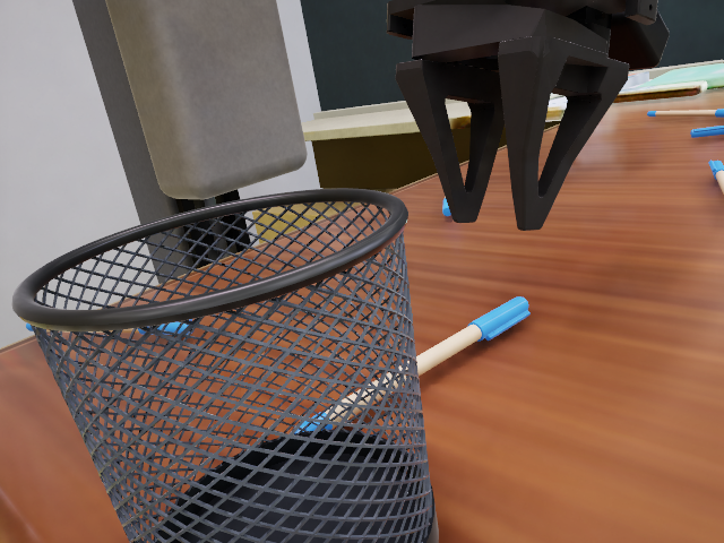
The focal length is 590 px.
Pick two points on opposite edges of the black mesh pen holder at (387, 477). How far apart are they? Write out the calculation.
Actual size ≈ 7.7 cm
Edge pixels: (62, 396), (417, 361)
Size in the image = √((417 − 62)² + (396 − 361)²) = 357 px
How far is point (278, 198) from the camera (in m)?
0.183
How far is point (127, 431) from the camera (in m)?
0.115
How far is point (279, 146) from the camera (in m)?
0.675
